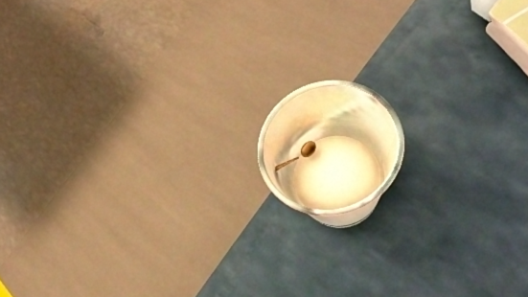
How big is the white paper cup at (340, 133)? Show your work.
True size ~ 7.6 cm
Edges: (291, 207), (370, 89)
Apparent size = sqrt((370 - 291)**2 + (207 - 89)**2) = 142 px
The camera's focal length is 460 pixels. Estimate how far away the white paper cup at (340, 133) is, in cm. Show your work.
Distance = focal length * true size / apparent size = 460 * 7.6 / 142 = 24.6 cm
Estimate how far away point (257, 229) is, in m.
0.330
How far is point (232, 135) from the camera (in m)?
1.206
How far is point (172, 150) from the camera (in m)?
1.256
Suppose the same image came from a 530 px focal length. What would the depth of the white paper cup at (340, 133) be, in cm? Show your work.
Distance = focal length * true size / apparent size = 530 * 7.6 / 142 = 28.4 cm
